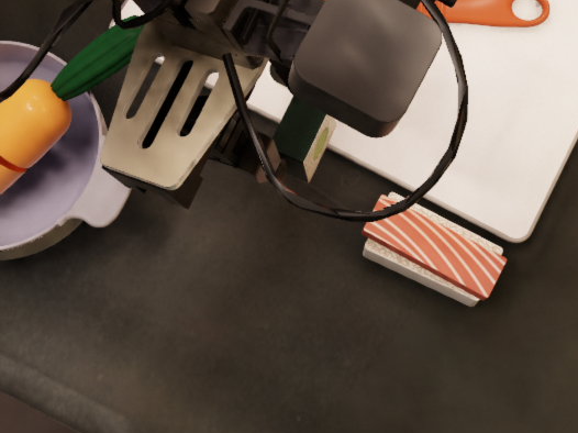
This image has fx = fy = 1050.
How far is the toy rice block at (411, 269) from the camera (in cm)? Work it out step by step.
Real span ≈ 6.9 cm
Opposite edges: (363, 246), (476, 302)
Span in pixels = √((476 − 363)² + (302 − 246)²) = 126 px
Depth = focal length × real span / span in pixels = 1050 × 6.9 / 126 = 57.5 cm
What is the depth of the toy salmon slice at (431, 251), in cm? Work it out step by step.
Real span ≈ 2.6 cm
Opposite edges: (423, 268), (444, 226)
Span in pixels = √((444 − 423)² + (268 − 226)²) = 47 px
Depth = focal length × real span / span in pixels = 1050 × 2.6 / 47 = 58.1 cm
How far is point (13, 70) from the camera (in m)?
0.597
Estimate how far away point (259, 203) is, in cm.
60.4
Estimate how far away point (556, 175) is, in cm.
60.9
